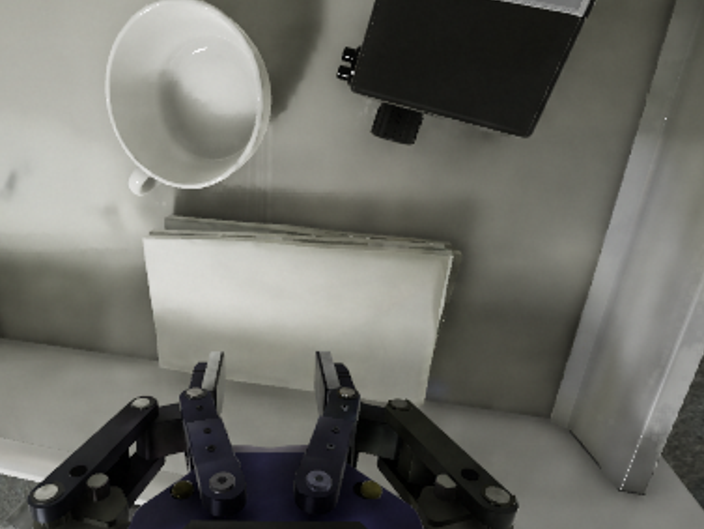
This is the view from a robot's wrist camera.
How far is point 536,324 to the white teacup at 197,88? Estimated: 0.276 m.
Say the depth of point 363,189. Roughly 0.327 m.
how about point 465,271, is it farther than 0.5 m from the camera
(yes/no) No.
Which one's further back, point 443,516 or point 536,324? Point 536,324 is the more distant one.
Which lies at a shorter distance from the camera: the white teacup at 197,88 or point 200,380? That would be point 200,380.
depth from camera for point 228,331 Depth: 0.321 m.
